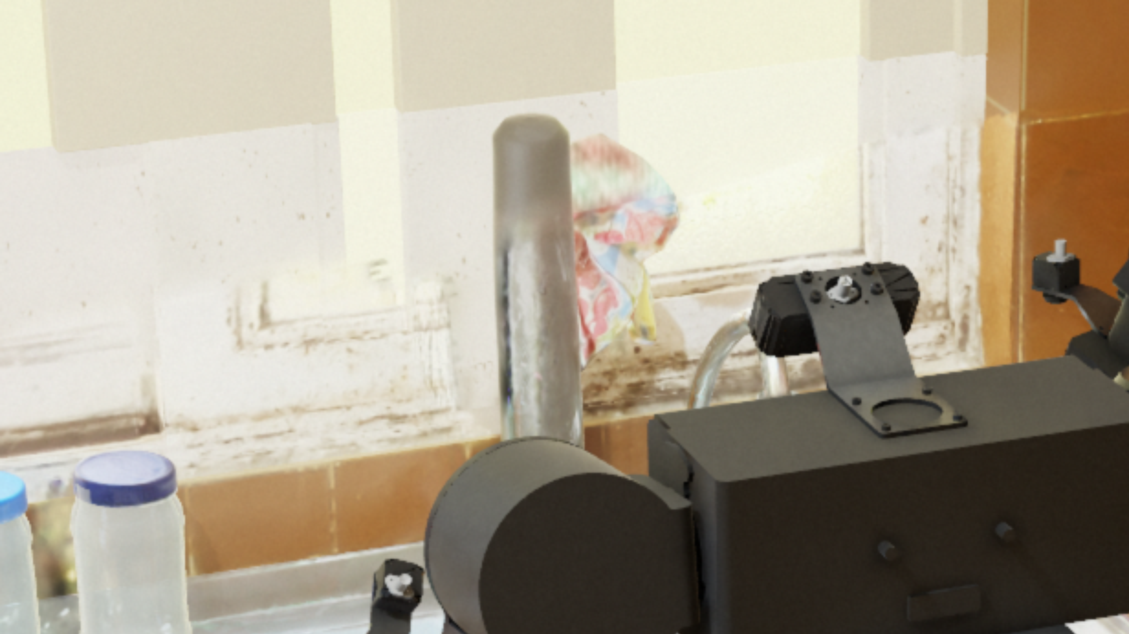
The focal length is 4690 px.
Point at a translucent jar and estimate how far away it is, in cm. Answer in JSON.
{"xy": [127, 601], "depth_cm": 313.8}
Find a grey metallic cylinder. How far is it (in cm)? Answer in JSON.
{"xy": [532, 176], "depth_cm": 316.4}
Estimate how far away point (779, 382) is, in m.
3.157
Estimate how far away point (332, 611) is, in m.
3.279
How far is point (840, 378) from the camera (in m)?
2.621
